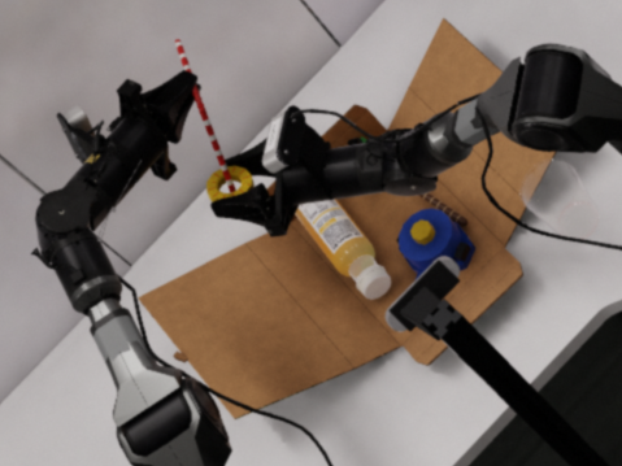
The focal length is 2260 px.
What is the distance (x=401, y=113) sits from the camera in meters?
2.87

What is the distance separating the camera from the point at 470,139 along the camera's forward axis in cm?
234.9

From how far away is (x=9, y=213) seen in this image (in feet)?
9.20

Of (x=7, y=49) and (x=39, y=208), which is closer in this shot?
(x=39, y=208)

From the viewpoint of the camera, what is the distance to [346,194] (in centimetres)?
249.8

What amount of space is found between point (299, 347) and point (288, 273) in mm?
128

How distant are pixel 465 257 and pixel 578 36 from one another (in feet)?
1.07

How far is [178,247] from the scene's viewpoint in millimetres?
2963

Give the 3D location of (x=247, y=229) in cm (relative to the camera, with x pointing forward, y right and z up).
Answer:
(292.3, -8.2, 0.5)

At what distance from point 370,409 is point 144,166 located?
0.46 meters

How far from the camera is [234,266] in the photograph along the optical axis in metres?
2.84

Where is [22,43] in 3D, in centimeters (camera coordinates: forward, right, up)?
(266.2, -34.0, 22.3)

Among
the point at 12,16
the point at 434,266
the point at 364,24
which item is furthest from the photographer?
the point at 364,24

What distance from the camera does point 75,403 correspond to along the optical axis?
292.6 cm

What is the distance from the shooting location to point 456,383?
2673 millimetres

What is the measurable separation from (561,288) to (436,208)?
21.5 centimetres

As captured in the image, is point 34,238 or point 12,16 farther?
point 34,238
